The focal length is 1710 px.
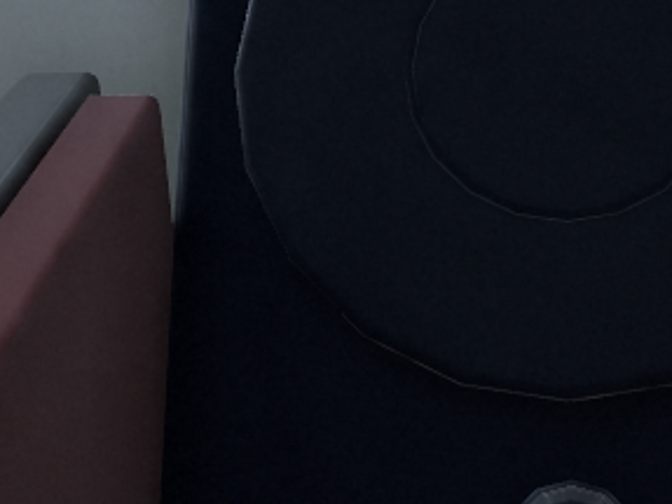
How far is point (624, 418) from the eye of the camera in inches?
2.93

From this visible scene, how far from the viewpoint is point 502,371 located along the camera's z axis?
7.5 centimetres

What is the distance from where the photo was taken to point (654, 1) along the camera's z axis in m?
0.079

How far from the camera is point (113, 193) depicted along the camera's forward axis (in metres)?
0.069

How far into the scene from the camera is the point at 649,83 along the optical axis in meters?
0.078

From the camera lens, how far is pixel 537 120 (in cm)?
7.8

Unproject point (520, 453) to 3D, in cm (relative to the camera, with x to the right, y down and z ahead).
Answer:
(0.8, 0.9, 7.5)

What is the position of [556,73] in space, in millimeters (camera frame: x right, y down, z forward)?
(10, -8, 78)

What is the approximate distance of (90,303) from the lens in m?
0.065

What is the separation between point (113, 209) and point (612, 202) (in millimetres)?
23

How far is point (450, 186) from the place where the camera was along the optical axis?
7.7cm

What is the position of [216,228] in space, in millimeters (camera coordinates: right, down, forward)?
(-5, -1, 79)

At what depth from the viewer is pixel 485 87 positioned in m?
0.079
